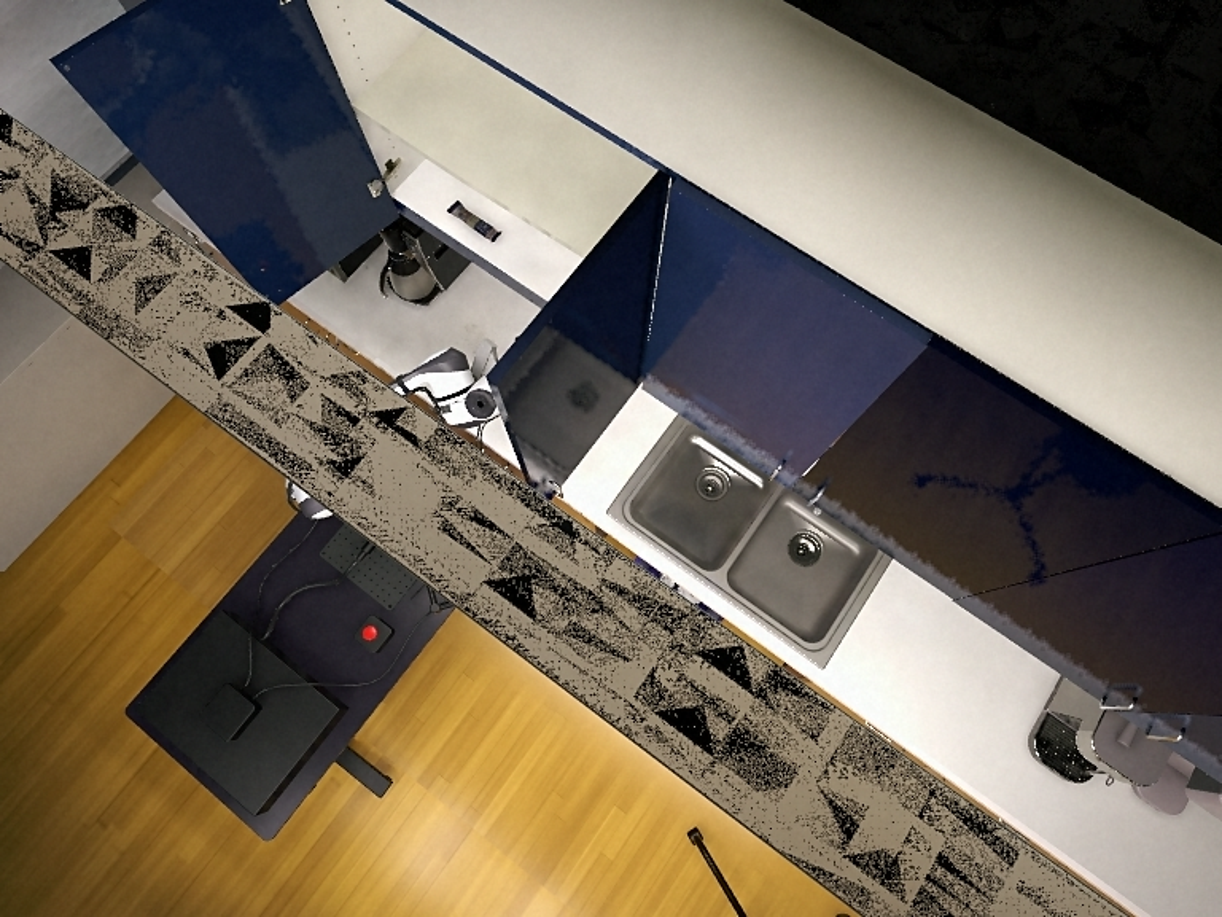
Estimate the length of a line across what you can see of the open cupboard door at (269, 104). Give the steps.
Actual span: about 42.6 cm
Endpoints: (160, 185), (330, 60)
Apparent span = sqrt((330 - 160)^2 + (185 - 60)^2) = 211 px
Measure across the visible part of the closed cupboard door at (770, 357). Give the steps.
Actual span: about 45.0 cm
Endpoints: (655, 286), (861, 413)
Apparent span = sqrt((861 - 655)^2 + (413 - 286)^2) = 242 px
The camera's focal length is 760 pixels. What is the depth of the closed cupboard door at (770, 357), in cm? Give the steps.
Distance = focal length * actual span / apparent span = 760 * 45.0 / 242 = 141.3 cm
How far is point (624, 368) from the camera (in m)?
1.69
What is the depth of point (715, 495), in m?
2.63
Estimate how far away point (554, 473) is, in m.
1.72
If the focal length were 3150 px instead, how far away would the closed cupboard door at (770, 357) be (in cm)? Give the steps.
Distance = focal length * actual span / apparent span = 3150 * 45.0 / 242 = 585.7 cm
